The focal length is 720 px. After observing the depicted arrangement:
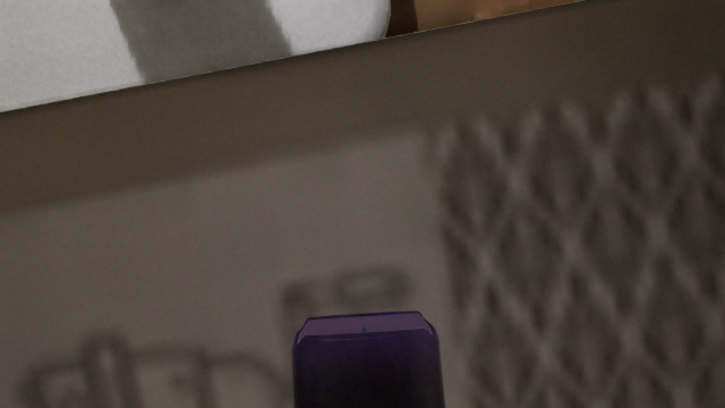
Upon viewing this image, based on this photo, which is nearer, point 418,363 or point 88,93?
point 418,363

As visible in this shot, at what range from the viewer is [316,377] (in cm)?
15.0

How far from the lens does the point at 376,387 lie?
15.0 centimetres

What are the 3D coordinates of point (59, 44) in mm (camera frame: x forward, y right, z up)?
(735, -308, 162)

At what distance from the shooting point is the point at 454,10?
98.6 cm

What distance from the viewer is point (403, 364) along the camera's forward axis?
15.0 centimetres

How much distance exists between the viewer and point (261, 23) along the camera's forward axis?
28.98 inches

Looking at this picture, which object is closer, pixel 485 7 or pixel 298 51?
pixel 298 51

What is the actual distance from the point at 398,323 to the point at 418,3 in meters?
0.875

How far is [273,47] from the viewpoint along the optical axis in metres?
0.738

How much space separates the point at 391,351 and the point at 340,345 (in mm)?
11

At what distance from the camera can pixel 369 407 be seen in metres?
0.150

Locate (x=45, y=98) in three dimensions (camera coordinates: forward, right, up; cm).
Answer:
(73.9, -32.4, 10.8)

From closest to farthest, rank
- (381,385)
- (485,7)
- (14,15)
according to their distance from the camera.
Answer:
(381,385) → (14,15) → (485,7)

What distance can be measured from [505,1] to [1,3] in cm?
62.0

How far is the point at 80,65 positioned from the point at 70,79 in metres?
0.018

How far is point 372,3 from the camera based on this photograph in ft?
2.416

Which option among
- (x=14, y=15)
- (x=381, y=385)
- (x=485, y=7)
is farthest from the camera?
(x=485, y=7)

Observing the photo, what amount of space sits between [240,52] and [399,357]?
63.1 centimetres

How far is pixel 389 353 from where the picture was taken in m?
0.149

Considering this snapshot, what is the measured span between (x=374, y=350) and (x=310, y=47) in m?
0.622

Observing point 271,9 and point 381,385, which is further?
point 271,9

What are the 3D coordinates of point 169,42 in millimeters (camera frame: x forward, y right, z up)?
(736, -197, 164)
